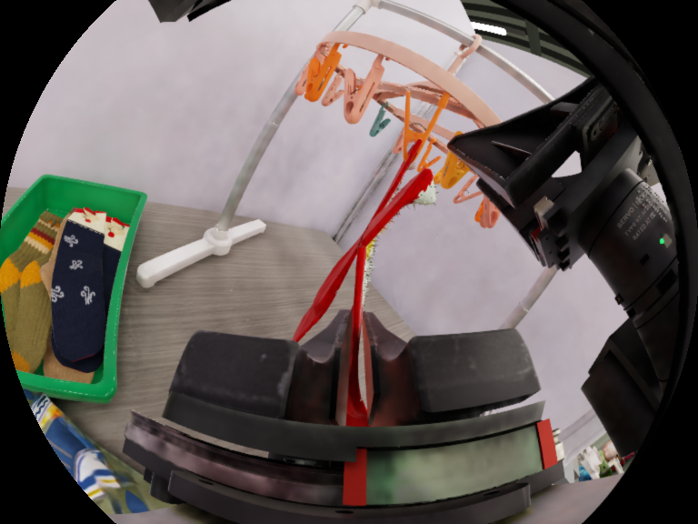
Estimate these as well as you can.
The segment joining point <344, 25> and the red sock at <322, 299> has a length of 0.402 metres.
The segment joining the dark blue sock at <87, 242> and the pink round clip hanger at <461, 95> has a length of 0.464 metres.
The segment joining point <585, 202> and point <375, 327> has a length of 0.115 metres.
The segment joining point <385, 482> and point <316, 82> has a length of 0.263 metres.
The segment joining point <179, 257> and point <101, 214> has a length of 0.184 metres.
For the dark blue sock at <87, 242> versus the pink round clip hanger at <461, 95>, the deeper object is the dark blue sock.
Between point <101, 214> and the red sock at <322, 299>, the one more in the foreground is the red sock at <322, 299>.
